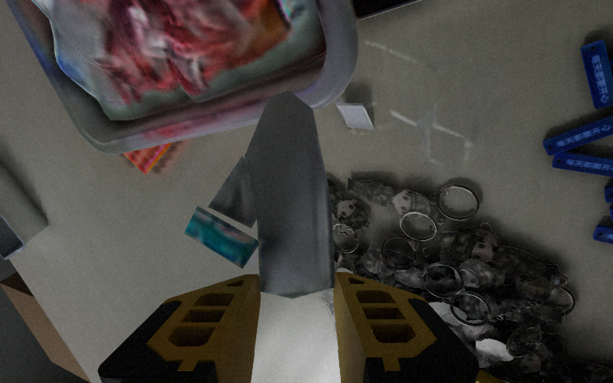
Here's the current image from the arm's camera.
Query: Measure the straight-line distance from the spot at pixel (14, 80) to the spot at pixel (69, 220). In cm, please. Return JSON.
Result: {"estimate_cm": 19}
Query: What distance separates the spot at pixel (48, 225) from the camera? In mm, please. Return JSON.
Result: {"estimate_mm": 539}
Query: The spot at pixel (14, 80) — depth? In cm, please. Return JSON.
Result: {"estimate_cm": 41}
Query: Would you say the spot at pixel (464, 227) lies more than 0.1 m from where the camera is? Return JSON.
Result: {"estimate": true}
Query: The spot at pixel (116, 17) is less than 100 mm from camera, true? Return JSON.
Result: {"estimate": false}
